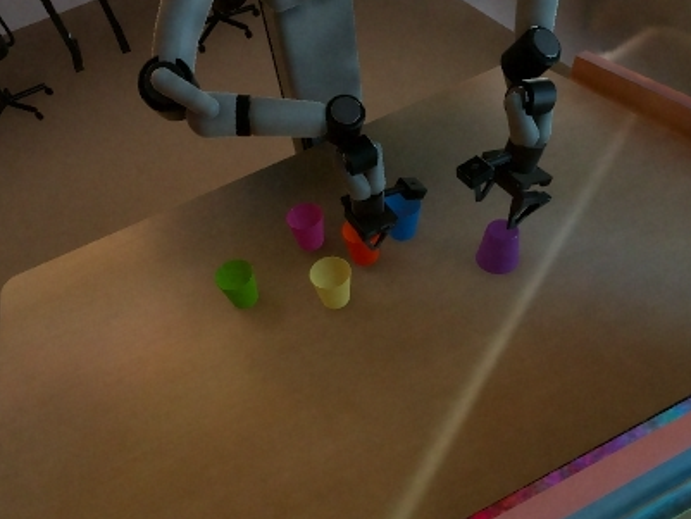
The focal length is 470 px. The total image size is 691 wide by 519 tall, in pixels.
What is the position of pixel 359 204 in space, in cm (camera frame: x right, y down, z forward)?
(2.1, -9.6, 80.1)

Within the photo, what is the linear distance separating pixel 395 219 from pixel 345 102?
0.212 meters

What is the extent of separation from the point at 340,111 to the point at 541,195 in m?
0.349

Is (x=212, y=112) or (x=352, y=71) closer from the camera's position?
(x=212, y=112)

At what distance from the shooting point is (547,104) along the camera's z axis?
2.441 ft

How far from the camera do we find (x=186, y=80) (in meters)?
0.707

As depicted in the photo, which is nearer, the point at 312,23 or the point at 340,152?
the point at 340,152

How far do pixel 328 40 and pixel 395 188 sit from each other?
377mm

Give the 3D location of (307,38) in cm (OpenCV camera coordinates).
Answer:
(-7.9, -44.8, 95.4)

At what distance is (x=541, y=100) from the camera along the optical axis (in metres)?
0.736

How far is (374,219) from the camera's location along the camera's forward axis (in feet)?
2.708

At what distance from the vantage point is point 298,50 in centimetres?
96.1

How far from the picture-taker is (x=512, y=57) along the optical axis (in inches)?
28.92

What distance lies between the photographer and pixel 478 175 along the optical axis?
2.461 feet

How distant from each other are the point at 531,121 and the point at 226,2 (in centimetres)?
58.0

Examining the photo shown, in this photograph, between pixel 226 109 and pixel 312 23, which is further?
pixel 312 23

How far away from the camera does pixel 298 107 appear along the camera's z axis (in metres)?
0.733
